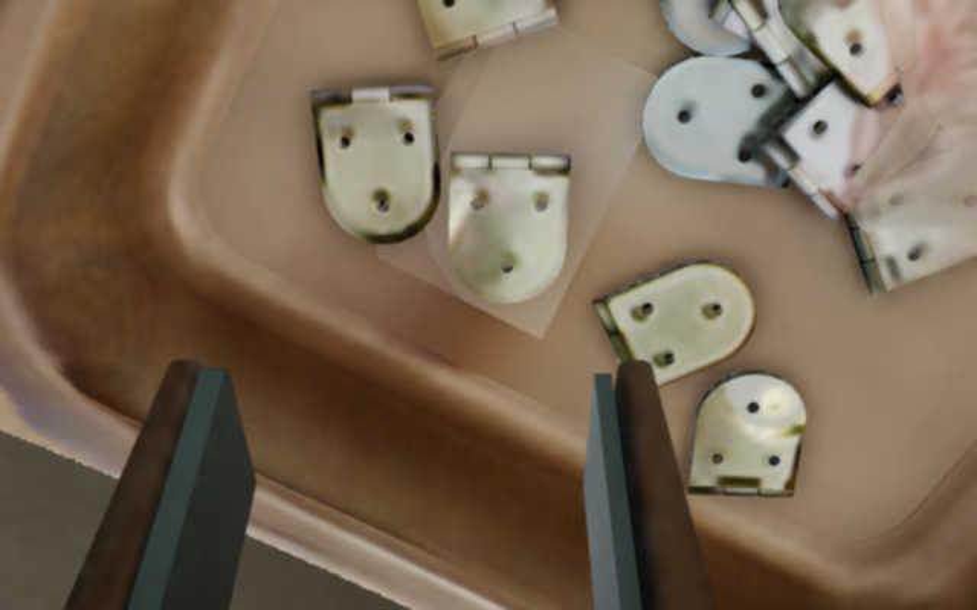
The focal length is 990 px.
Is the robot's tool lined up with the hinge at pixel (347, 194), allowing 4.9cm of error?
no

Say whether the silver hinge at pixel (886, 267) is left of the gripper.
no

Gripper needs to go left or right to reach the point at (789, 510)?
right

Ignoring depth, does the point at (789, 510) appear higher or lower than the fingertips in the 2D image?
lower

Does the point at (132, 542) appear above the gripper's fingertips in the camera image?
no

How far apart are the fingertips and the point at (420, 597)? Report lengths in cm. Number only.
14.3

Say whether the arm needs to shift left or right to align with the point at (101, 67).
left

